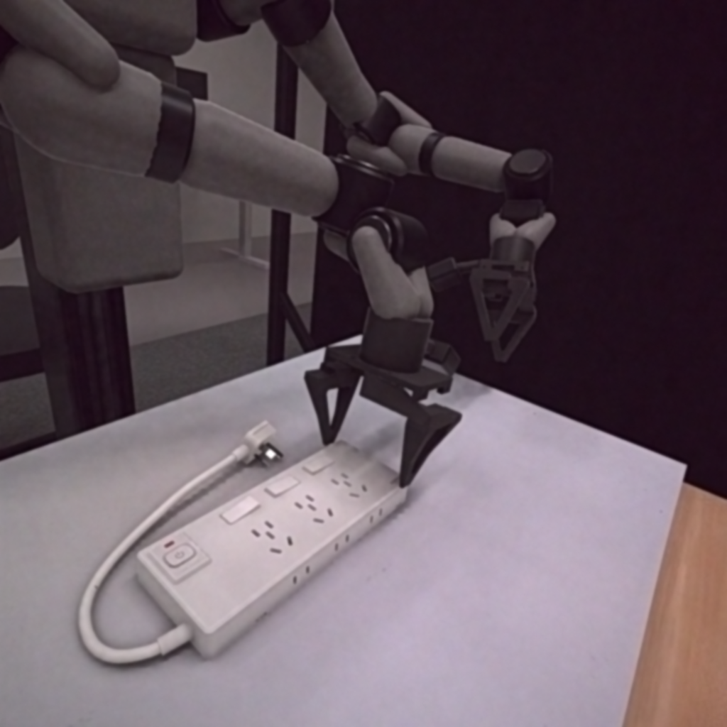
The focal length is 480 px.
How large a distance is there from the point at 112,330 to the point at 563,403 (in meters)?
1.434

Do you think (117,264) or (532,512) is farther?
(117,264)

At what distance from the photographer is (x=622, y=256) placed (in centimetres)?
140.9

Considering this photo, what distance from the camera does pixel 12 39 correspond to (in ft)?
0.883

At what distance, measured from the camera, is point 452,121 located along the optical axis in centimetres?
158.6

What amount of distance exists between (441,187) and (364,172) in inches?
54.73

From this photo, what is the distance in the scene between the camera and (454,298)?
1.789 m

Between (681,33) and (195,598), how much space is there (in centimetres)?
158.7

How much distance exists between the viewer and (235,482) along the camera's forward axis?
441 millimetres

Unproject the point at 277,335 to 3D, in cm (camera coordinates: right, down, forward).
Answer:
(-34.1, -11.2, 189.4)

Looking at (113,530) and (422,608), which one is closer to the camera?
(422,608)

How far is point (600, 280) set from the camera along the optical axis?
58.19 inches

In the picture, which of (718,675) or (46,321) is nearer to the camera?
(718,675)

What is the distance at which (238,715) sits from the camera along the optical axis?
0.266 m

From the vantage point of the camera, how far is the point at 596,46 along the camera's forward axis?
1294mm

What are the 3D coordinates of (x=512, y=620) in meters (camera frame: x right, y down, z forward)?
(0.107, 0.185, 0.342)

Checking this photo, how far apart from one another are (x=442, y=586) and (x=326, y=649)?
0.335 feet
